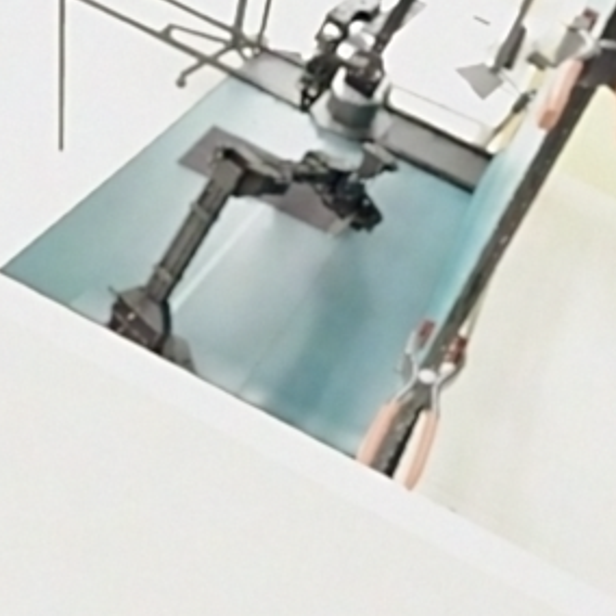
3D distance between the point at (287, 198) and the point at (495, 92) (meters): 0.9
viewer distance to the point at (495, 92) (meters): 2.2
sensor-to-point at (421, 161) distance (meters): 1.9
